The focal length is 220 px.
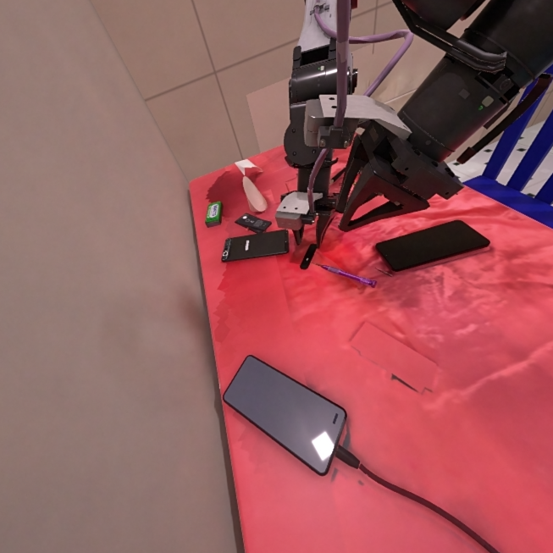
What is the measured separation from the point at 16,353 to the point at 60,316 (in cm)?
3.7

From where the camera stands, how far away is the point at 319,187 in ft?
1.248

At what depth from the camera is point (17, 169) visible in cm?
15.7

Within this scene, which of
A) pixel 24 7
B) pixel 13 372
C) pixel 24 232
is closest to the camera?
pixel 13 372

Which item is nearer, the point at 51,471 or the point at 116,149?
the point at 51,471

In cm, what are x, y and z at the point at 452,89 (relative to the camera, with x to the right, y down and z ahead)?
(11.9, -12.9, 15.7)

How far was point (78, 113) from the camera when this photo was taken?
10.61 inches

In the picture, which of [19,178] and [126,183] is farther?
[126,183]

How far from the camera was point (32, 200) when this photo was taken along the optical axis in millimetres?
160

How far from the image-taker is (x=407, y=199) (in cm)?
20.5

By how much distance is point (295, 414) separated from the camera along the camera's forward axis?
28.9 centimetres

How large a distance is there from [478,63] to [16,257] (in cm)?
31.3

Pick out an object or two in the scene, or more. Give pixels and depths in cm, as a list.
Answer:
- black phone (440, 246): 40.4 cm
- dark grey phone (268, 407): 29.9 cm

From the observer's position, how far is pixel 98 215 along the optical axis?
0.765 ft

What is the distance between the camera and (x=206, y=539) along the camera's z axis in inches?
8.33

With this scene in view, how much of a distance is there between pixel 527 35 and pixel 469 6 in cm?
3.6

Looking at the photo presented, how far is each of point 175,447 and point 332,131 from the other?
312mm

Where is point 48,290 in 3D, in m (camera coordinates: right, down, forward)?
(-0.158, 0.009, 0.147)
